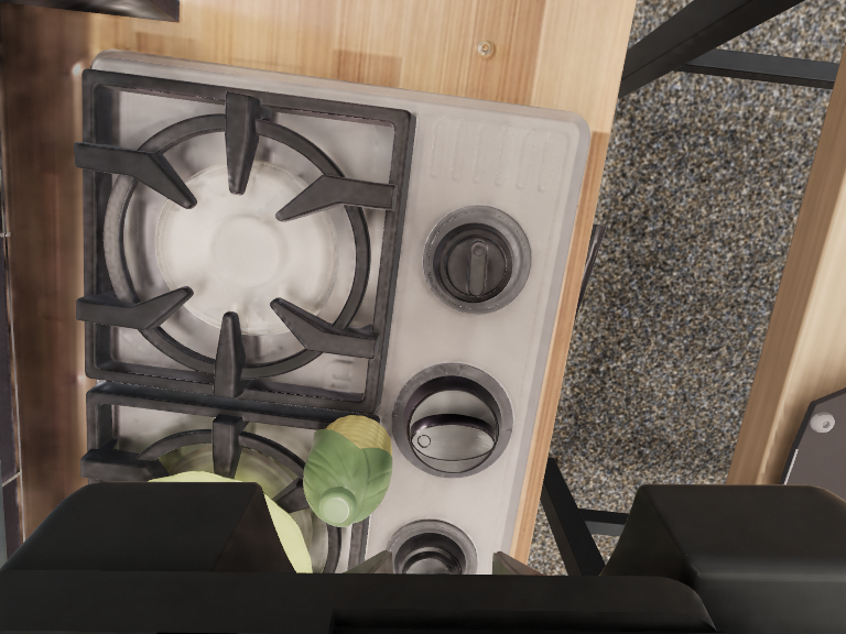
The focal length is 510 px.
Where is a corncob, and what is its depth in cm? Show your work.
Location: (356, 449)
Opposite edges: (347, 416), (347, 527)
Apparent size = 527 - 416 = 111 px
Actual size ≈ 4.8 cm
Depth = focal length * actual size / apparent size = 510 * 4.8 / 111 = 22.1 cm
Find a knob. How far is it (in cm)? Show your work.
Location: (453, 415)
Opposite edges: (416, 388), (486, 458)
Apparent size = sqrt((486 - 416)^2 + (458 - 388)^2) = 99 px
Actual size ≈ 4.7 cm
Depth = focal length * actual size / apparent size = 510 * 4.7 / 99 = 24.2 cm
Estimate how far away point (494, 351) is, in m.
0.24
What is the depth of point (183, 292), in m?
0.21
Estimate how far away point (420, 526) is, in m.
0.26
